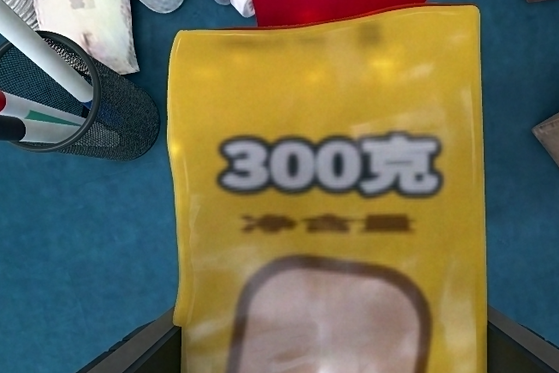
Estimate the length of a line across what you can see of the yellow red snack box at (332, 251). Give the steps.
True size ≈ 5.9 cm
Edges: (178, 252), (486, 251)
Apparent size = sqrt((486 - 178)^2 + (252 - 251)^2) = 308 px
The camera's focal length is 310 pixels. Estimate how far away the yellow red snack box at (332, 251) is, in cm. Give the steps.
Depth = focal length * true size / apparent size = 310 * 5.9 / 308 = 5.9 cm
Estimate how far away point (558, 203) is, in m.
0.326
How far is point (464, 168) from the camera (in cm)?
6.0
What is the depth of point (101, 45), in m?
0.299
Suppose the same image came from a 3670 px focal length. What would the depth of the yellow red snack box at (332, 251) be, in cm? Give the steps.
Depth = focal length * true size / apparent size = 3670 * 5.9 / 308 = 70.3 cm
